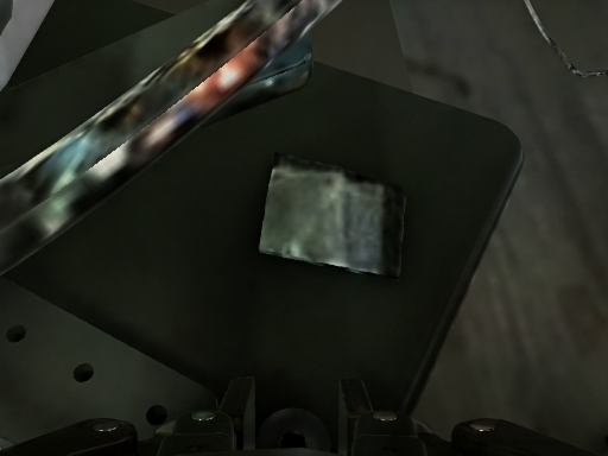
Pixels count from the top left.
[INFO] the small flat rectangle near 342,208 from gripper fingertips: 75 mm
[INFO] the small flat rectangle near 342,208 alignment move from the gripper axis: right 15 mm, up 56 mm
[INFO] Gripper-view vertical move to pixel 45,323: up
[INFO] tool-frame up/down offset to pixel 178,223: up 51 mm
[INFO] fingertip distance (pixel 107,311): 71 mm
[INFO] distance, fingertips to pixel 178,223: 83 mm
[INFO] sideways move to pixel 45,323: left 74 mm
